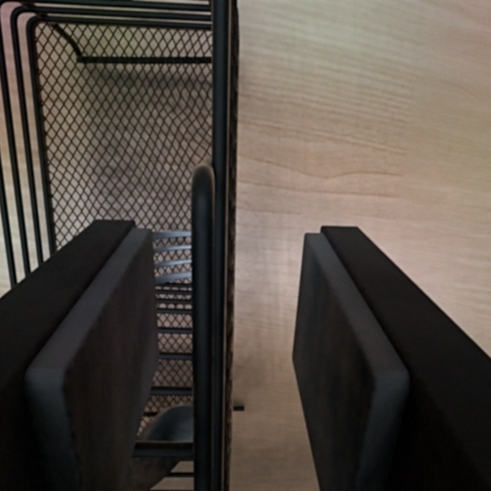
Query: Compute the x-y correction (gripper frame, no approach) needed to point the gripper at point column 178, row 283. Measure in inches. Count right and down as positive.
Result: [-1.0, 1.7]
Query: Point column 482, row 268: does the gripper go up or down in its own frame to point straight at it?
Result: down
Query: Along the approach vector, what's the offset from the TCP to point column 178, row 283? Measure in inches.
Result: 3.5
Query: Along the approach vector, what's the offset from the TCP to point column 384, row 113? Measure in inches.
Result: 5.3
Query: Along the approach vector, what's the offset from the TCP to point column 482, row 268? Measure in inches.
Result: 4.8
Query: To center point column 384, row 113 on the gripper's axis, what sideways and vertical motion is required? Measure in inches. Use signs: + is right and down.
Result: [3.0, -1.0]
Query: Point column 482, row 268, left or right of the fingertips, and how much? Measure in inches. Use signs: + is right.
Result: 5.4
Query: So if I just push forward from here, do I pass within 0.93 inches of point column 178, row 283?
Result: Nope.
